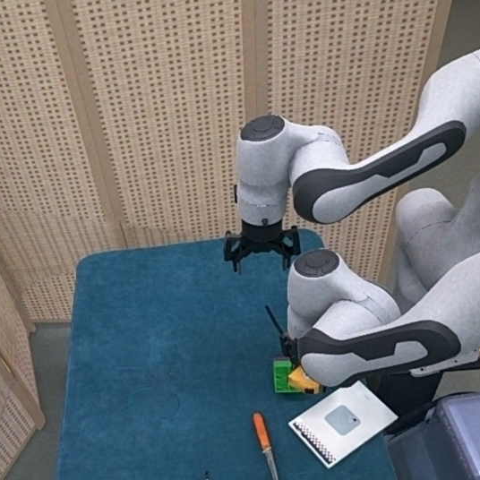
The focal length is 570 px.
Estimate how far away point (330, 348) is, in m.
0.796
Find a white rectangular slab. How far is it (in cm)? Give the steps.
Pixel: (342, 414)
Edges: (326, 397), (360, 445)
Span in the image = √((360 - 326)² + (445 - 397)²) = 59 px
Physical span ≈ 12.6 cm
Depth = focal length · physical span / span in the image = 570 · 12.6 / 59 = 121.7 cm
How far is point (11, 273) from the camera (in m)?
2.247
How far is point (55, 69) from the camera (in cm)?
157.5
